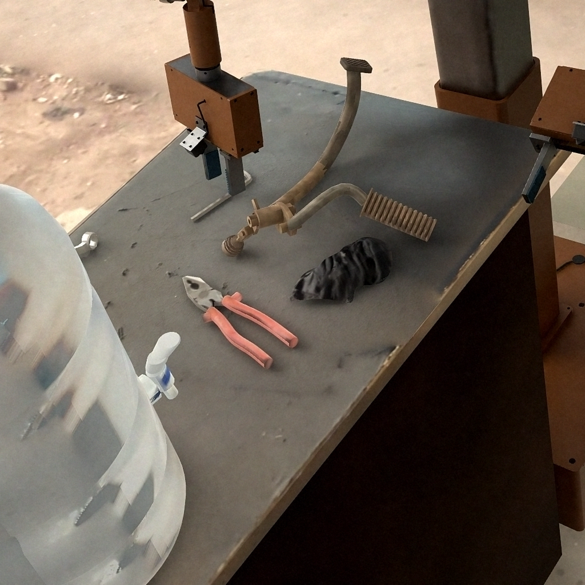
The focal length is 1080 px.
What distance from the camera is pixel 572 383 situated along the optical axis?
2151 millimetres

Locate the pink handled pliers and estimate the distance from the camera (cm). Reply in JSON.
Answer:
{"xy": [207, 298], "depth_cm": 139.5}

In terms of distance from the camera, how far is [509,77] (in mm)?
1792

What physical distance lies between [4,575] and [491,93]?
3.790 ft

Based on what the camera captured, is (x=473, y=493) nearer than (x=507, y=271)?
No

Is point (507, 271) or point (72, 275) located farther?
point (507, 271)

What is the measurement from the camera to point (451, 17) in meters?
1.734

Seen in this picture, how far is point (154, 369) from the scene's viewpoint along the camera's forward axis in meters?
1.158

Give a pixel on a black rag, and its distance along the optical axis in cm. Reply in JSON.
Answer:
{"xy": [325, 281], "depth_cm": 135.5}

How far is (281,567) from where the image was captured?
1.299 m

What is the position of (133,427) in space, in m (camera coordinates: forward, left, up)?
(1.045, 0.154, -0.130)

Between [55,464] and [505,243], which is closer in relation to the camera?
[55,464]

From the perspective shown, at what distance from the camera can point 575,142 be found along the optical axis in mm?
1293

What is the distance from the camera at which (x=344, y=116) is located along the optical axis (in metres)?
1.526

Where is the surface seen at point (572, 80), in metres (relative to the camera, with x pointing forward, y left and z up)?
(1.304, -0.339, 0.256)

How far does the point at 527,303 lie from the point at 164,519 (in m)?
0.774

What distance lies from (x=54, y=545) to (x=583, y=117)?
0.770 m

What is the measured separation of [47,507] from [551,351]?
1.468m

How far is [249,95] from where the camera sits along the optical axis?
1.397m
